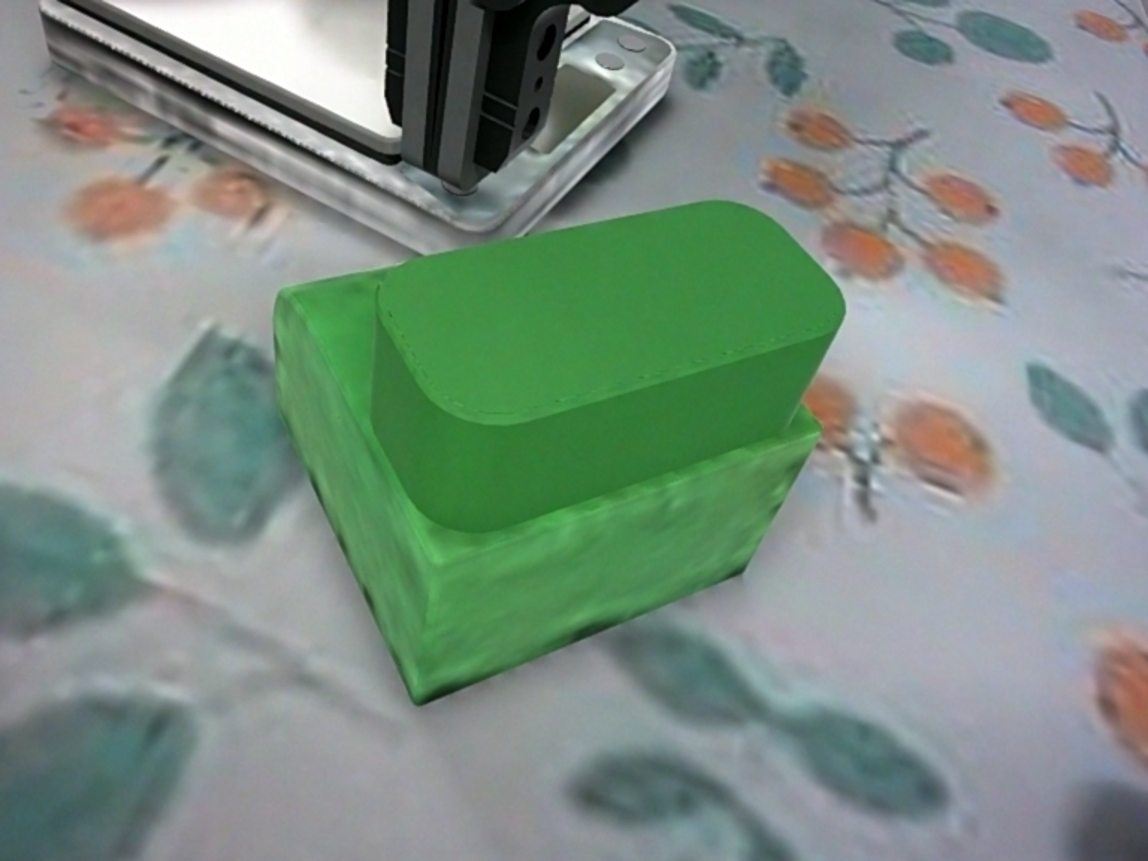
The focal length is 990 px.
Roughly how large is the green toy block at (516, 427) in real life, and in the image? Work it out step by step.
Actual size ≈ 8.2 cm
Edges: (322, 508), (842, 294)
Size in the image = √((842 - 322)² + (508 - 294)²) = 562 px
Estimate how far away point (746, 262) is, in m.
0.13
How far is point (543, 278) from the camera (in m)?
0.12
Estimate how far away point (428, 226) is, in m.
0.20
